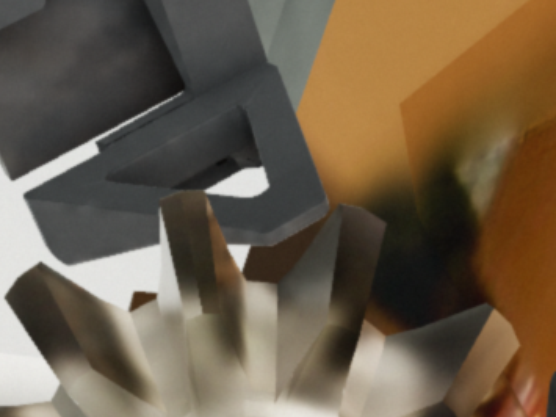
I'd like to know the distance between the surface at x=353, y=57 and the surface at x=331, y=187. Report lengths in cm.
=> 10.5
Report the depth value at the surface at x=121, y=44. Report lengths in cm.
=> 33.3
How far does the surface at x=415, y=372 lie from the point of view of this shot (cm)?
=> 12.3
